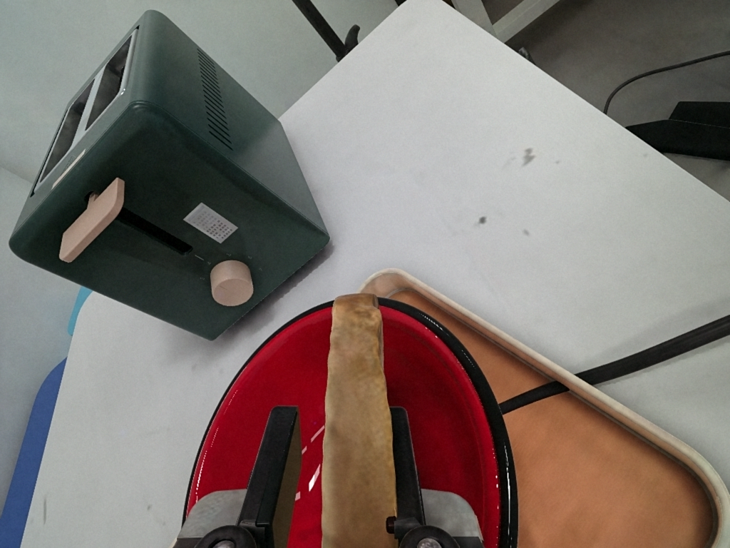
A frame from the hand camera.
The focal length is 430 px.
### The bread slice at (361,474) and the green toaster at (169,188): which of them is farther from the lens?
The green toaster

### Say the depth of pixel (87,141). I need it in cm.
24.1 cm

### What's the z-distance of pixel (591,511) from the camera (cm)?
16.0 cm

### pixel (672,202) further than 8 cm from cam
Reply YES or NO.
YES

### Depth of pixel (266,526) from the viewer (cm)?
8.5 cm

### Need the closer of pixel (714,217) and pixel (364,442) to the camera.
Pixel (364,442)

### What's the camera depth reading for pixel (279,351) (cm)?
21.7 cm

### How distant is pixel (279,351) from the bread slice at (361,474) (cm)?
13.4 cm

